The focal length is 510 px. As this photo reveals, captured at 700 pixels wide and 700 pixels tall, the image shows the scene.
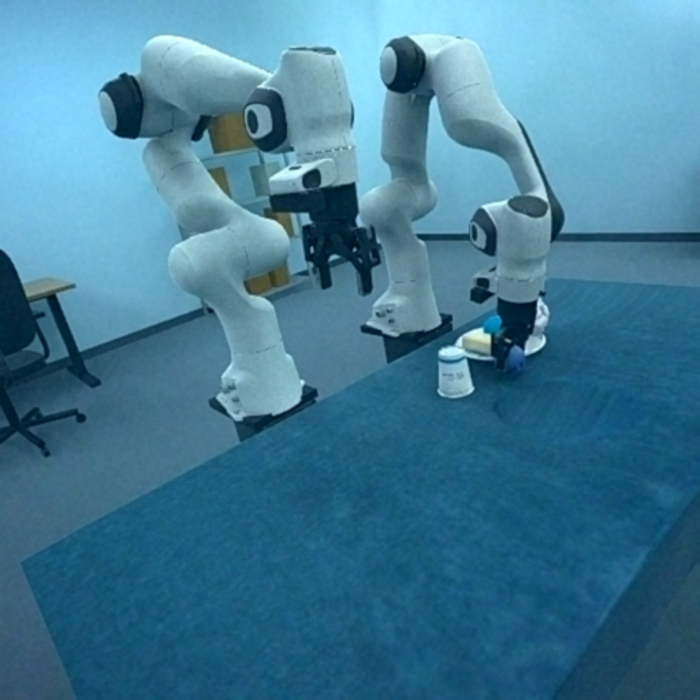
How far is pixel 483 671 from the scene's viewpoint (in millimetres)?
507

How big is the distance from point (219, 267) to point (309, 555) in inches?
21.02

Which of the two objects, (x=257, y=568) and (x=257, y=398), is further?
(x=257, y=398)

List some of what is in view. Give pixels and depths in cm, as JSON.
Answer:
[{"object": "white cup", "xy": [455, 375], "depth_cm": 101.3}]

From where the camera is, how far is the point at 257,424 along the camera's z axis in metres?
1.05

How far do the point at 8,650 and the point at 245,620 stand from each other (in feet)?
4.77

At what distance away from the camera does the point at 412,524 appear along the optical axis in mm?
717

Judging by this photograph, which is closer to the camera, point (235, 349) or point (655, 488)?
point (655, 488)

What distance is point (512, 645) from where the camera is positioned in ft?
1.73

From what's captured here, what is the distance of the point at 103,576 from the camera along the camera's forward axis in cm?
73.2

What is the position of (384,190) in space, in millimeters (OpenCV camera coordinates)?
(84, -382, 1222)

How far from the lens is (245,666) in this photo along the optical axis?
0.56 m

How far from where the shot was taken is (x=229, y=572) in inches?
27.35

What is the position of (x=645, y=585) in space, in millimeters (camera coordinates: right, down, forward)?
(352, 281, 606)

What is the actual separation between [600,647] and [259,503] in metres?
0.51

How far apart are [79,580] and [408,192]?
1037 millimetres

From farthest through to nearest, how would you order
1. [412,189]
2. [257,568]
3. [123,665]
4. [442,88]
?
[412,189] → [442,88] → [257,568] → [123,665]

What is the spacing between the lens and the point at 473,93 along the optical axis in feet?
3.10
